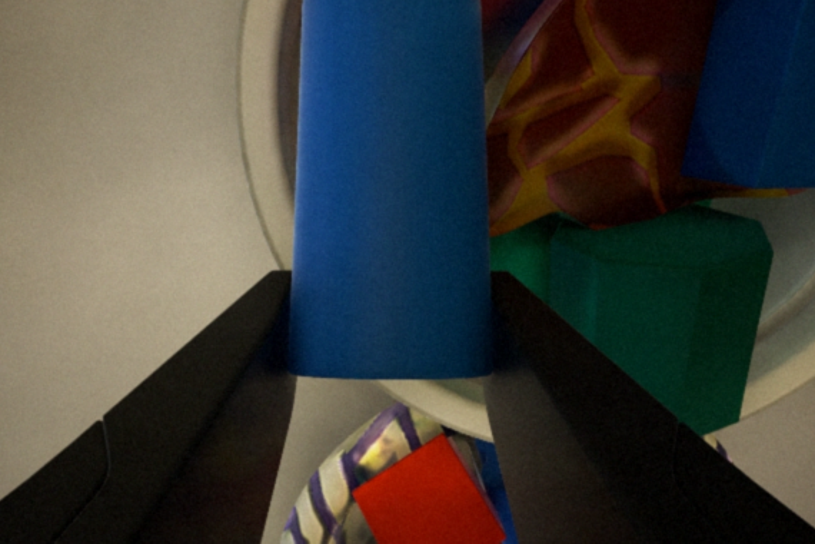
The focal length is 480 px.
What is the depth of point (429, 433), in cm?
13.2
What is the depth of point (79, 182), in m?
0.15
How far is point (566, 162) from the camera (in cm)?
9.7
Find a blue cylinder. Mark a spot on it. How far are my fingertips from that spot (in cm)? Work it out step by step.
Where the fingertips would meet: at (379, 296), depth: about 8.0 cm
Blue cylinder: at (361, 262), depth: about 5.9 cm
Ahead = object depth - fingertip depth = 5.9 - 8.0 = -2.1 cm
Right of the fingertips: about -0.2 cm
Down from the fingertips: about -0.6 cm
Distance = sqrt(ahead^2 + right^2 + down^2) = sqrt((-2.1)^2 + (-0.2)^2 + (-0.6)^2) = 2.2 cm
